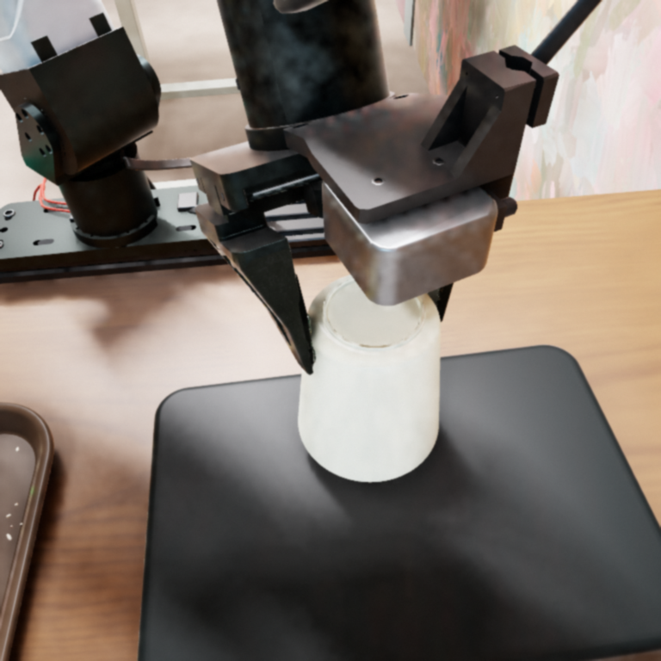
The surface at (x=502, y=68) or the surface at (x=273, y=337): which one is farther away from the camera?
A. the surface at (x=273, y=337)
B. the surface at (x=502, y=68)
A. the surface at (x=273, y=337)
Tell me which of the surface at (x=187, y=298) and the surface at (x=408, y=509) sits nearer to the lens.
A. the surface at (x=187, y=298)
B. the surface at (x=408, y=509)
B. the surface at (x=408, y=509)
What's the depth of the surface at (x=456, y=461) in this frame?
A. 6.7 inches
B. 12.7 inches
B. 12.7 inches
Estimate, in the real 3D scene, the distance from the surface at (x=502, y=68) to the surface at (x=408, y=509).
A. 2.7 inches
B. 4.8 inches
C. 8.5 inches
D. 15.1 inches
C. 8.5 inches
